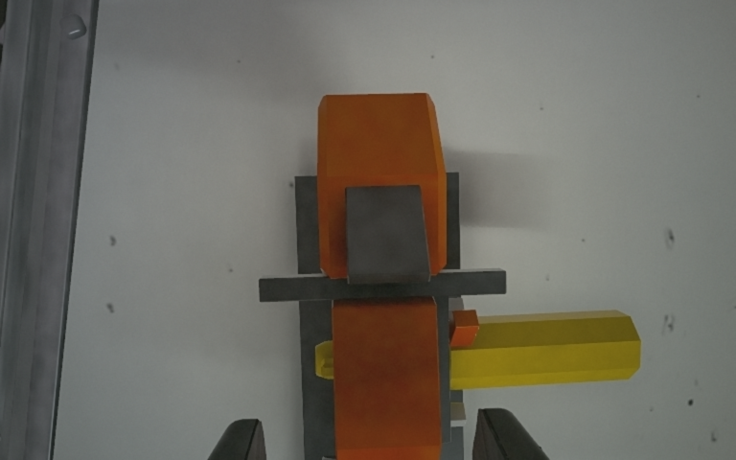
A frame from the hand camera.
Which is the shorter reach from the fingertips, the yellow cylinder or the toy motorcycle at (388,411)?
the toy motorcycle
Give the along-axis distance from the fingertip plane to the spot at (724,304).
88 mm
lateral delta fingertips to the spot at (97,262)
left by 90 mm
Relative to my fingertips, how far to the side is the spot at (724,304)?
right by 135 mm
